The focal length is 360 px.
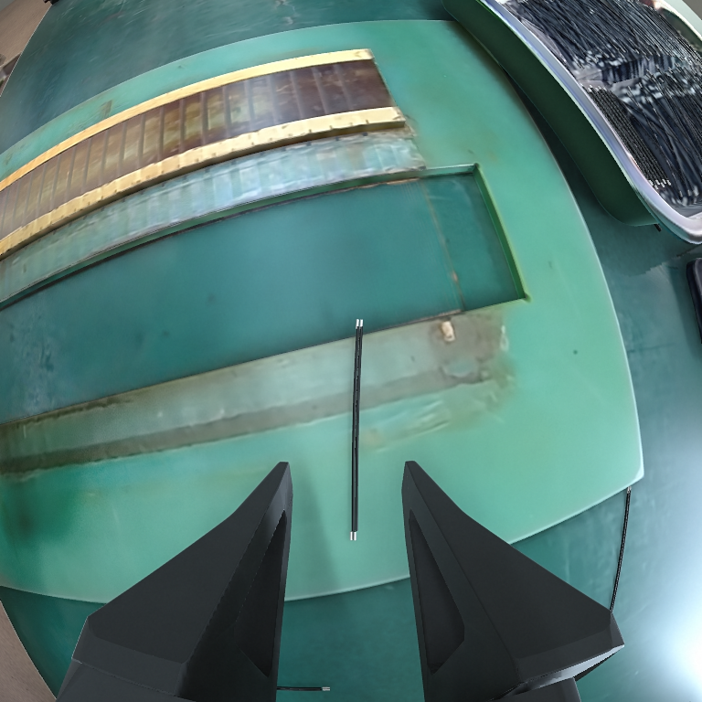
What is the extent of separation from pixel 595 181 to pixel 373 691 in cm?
28.3

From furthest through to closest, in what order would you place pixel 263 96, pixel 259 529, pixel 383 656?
1. pixel 263 96
2. pixel 383 656
3. pixel 259 529

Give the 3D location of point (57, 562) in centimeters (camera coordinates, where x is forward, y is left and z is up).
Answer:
(11.9, 15.2, -11.0)

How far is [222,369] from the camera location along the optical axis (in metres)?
0.134

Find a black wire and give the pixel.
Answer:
[358, 356]

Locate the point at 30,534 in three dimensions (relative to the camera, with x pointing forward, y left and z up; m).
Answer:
(0.120, 0.171, -0.098)

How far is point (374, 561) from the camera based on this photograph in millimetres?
126

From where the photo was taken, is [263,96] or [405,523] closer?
[405,523]

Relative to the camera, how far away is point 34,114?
0.158 m

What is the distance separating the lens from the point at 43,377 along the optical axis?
13.6 cm

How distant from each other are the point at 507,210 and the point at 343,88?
10.1cm

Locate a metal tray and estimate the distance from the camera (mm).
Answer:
[620,175], 121 mm

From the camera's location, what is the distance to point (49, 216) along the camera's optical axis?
13.5cm

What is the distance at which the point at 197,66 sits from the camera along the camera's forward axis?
154 millimetres

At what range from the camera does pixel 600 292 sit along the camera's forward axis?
14.2cm

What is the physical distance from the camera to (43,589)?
0.116 m

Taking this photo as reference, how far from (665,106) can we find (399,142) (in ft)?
0.694

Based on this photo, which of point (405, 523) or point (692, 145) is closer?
point (405, 523)

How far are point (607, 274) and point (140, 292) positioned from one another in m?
0.227
